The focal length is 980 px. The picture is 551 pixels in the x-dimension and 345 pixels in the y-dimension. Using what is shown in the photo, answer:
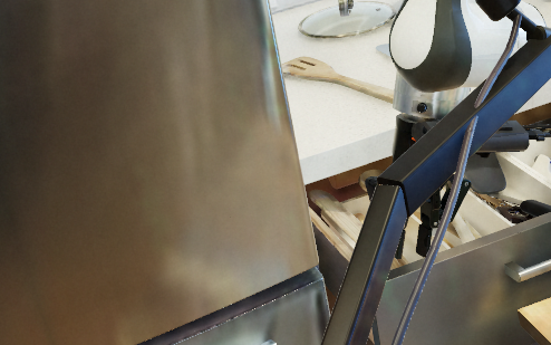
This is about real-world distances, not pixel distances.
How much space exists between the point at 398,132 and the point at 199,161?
0.29 metres

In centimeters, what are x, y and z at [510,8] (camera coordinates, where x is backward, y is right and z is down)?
(-76.5, 18.3, -12.8)

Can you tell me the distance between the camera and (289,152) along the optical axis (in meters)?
1.03

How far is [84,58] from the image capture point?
89.8cm

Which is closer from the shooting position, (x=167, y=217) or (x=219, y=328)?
(x=167, y=217)

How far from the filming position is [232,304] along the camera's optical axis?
109.4cm

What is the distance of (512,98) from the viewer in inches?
29.25

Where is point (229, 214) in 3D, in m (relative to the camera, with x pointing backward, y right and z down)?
(-1.020, -0.048, 0.044)

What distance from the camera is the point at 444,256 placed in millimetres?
1095

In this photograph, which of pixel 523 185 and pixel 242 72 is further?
pixel 523 185

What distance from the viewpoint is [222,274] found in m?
1.04

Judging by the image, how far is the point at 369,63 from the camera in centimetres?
154.5

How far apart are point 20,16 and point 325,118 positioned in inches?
23.58

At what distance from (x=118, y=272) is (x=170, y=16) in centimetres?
26.1

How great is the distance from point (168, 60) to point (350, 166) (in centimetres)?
43.7

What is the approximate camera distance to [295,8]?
1880mm

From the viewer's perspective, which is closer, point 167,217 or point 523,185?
point 167,217
